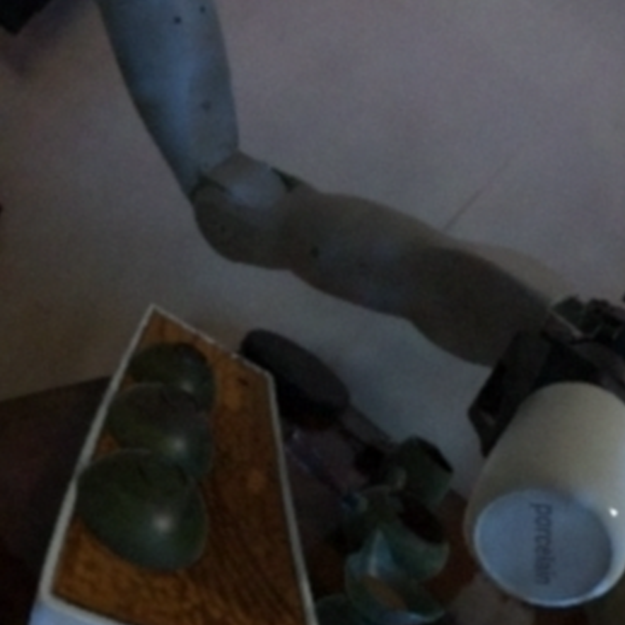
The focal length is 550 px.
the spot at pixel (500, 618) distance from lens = 46.7 centimeters.
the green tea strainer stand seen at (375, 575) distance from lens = 33.3 centimeters.
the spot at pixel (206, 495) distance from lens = 33.0 centimeters.
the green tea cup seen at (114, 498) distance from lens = 24.8 centimeters.
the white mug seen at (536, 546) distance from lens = 19.2 centimeters.
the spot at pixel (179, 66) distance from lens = 52.0 centimeters.
